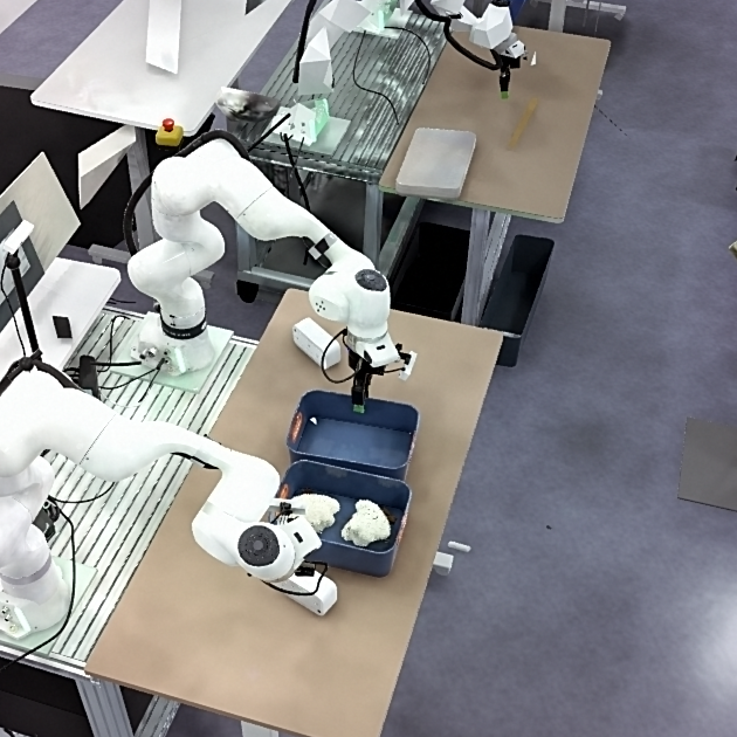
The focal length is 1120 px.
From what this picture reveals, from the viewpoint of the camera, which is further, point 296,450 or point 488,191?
point 488,191

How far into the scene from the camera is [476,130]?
3.822 metres

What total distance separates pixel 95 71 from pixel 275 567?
8.558ft

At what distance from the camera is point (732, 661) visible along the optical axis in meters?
3.230

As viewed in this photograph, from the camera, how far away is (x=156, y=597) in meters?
2.298

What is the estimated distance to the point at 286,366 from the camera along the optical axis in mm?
2783

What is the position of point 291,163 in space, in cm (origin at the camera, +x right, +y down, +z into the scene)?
(-25.5, -68.3, 371.5)

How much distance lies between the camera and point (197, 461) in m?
1.947

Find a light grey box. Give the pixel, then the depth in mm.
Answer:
(450, 156), 3624 mm

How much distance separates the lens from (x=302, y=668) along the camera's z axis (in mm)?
2187

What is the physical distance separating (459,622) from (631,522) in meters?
0.691

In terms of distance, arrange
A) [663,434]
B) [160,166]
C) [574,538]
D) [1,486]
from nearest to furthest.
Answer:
[1,486] → [160,166] → [574,538] → [663,434]

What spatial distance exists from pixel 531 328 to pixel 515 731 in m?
1.663

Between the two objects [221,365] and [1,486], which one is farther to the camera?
[221,365]

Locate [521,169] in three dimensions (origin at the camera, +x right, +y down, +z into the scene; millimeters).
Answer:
(501, -654, 3660)

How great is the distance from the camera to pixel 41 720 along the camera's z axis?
2.755 m

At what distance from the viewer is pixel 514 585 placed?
3405 mm

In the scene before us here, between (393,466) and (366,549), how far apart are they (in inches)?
9.55
